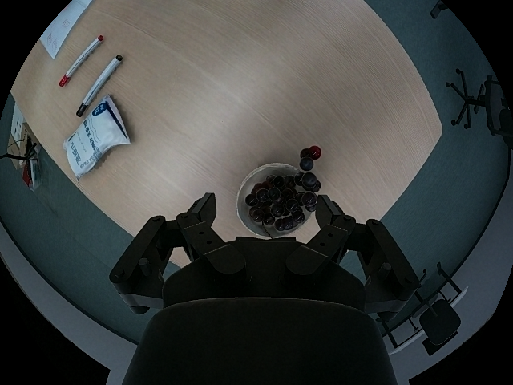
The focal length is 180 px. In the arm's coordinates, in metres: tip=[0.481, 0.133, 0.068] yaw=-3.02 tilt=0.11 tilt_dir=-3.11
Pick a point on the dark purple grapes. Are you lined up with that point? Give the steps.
Dark purple grapes: at (264, 197)
Where the gripper would land: (258, 171)
Offset right in the image ≈ 0.008 m
Offset up in the image ≈ -0.036 m
Image right, in the arm's axes = (cos(yaw), sin(yaw)) = (cos(-3.02), sin(-3.02)) = (-0.993, -0.121)
Image up, in the arm's axes = (-sin(yaw), cos(yaw)) = (0.121, -0.993)
Move = offset right × image right + offset up × image up = 0.008 × (-0.993, -0.121) + (-0.036) × (0.121, -0.993) = (-0.012, 0.035) m
Target = tip + move = (0.481, 0.133) + (-0.012, 0.035) = (0.469, 0.168) m
Length of the move = √((-0.012)² + 0.035²) = 0.037 m
Lined up (within 0.02 m)? 0.037 ≥ 0.02, so no
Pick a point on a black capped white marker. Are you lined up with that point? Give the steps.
Black capped white marker: at (100, 82)
Where the gripper would land: (258, 171)
Offset right in the image ≈ -0.274 m
Offset up in the image ≈ 0.172 m
Image right, in the arm's axes = (cos(yaw), sin(yaw)) = (cos(-3.02), sin(-3.02)) = (-0.993, -0.121)
Image up, in the arm's axes = (-sin(yaw), cos(yaw)) = (0.121, -0.993)
Move = offset right × image right + offset up × image up = -0.274 × (-0.993, -0.121) + 0.172 × (0.121, -0.993) = (0.293, -0.138) m
Target = tip + move = (0.481, 0.133) + (0.293, -0.138) = (0.774, -0.005) m
Length of the move = √(0.293² + (-0.138)²) = 0.324 m
Lined up (within 0.02 m)? 0.324 ≥ 0.02, so no
